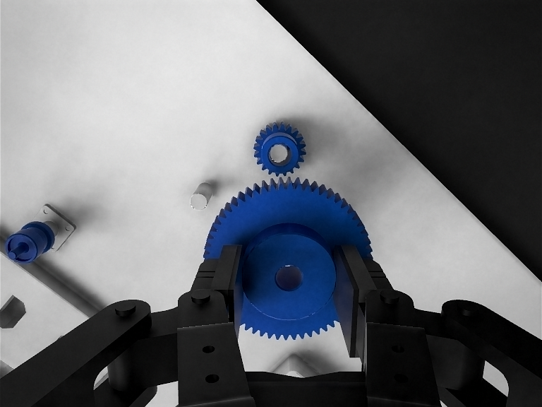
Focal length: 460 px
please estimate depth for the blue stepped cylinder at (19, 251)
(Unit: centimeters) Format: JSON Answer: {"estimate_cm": 18.7}
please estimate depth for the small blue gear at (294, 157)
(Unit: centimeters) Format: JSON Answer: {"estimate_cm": 18.6}
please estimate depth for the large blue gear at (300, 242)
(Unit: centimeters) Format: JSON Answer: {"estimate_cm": 15.5}
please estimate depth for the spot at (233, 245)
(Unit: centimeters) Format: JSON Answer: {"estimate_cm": 15.8}
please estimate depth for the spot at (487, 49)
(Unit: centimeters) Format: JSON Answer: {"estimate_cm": 20.0}
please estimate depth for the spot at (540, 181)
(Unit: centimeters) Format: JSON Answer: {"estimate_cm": 21.7}
